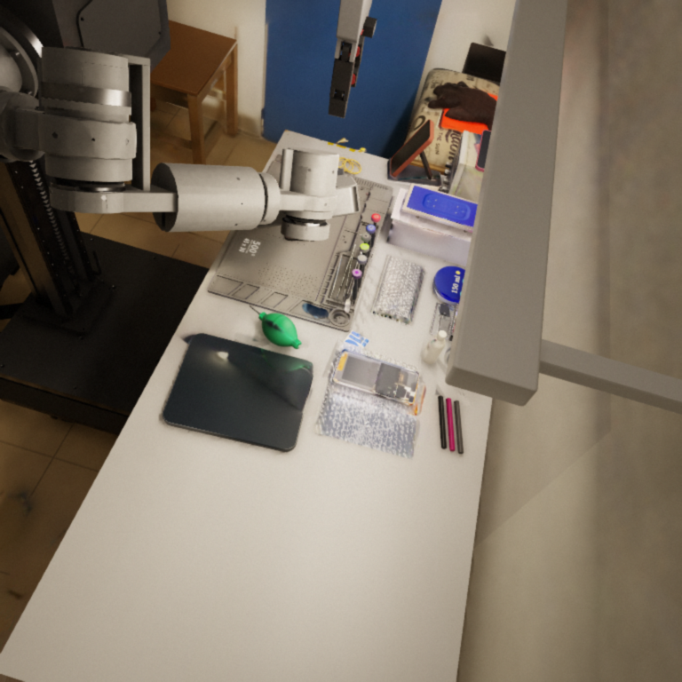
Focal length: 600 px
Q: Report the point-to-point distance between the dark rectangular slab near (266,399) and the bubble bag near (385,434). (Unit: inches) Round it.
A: about 9 in
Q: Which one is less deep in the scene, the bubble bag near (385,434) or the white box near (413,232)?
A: the bubble bag
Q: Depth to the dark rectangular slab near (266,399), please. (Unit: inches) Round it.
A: about 43 in
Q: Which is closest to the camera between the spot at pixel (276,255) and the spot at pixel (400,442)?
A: the spot at pixel (400,442)
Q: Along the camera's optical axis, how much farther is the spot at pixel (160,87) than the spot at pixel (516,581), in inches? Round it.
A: about 55 in
